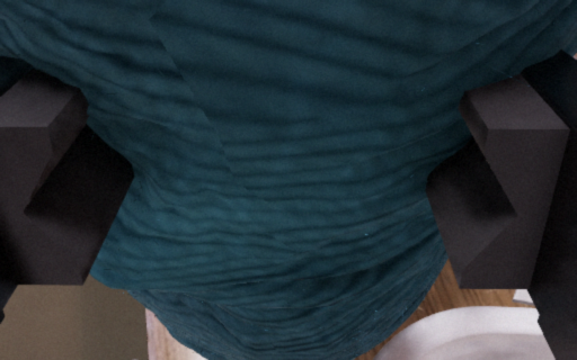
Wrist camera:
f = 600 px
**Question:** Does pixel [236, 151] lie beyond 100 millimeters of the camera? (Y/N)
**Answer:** N

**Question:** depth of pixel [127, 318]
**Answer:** roughly 139.7 centimeters

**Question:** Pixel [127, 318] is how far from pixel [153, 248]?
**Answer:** roughly 138.6 centimeters

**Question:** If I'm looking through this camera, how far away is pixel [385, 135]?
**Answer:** roughly 6.7 centimeters

